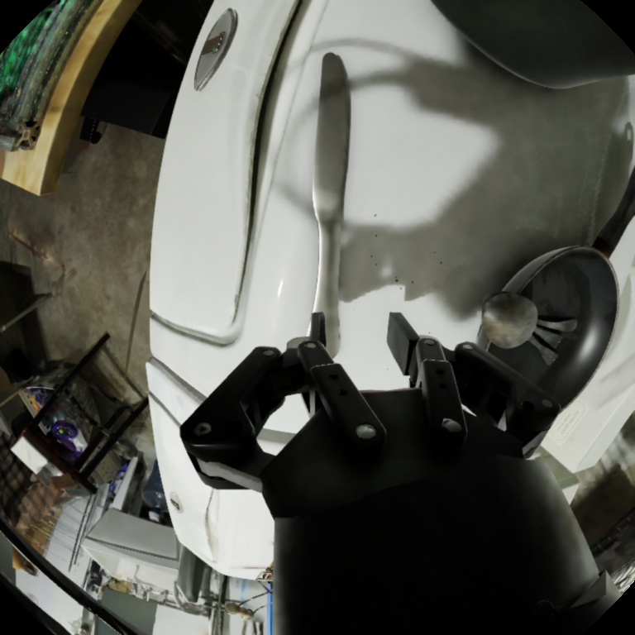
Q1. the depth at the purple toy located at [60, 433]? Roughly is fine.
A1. around 111cm

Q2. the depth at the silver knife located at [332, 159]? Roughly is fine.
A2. around 16cm

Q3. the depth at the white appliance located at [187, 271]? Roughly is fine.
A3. around 23cm

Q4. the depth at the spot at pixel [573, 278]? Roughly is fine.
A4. around 20cm

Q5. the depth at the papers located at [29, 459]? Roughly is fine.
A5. around 61cm

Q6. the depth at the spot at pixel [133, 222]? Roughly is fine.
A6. around 99cm

